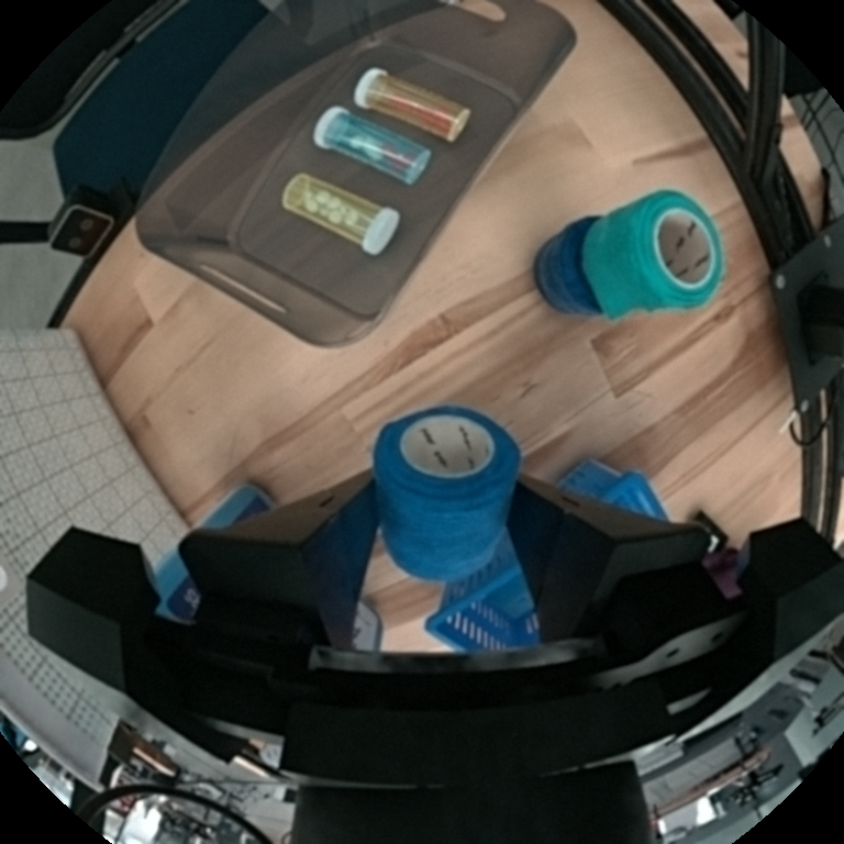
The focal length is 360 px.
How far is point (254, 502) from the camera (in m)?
0.22
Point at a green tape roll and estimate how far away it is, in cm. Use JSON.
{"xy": [669, 230], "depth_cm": 10.6}
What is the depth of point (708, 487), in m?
0.23
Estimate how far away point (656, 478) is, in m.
0.23
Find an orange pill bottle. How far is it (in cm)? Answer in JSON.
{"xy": [423, 111], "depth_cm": 14.6}
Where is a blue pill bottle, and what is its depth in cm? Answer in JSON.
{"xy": [362, 135], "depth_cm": 14.9}
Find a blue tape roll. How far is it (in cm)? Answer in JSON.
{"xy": [462, 522], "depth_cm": 9.8}
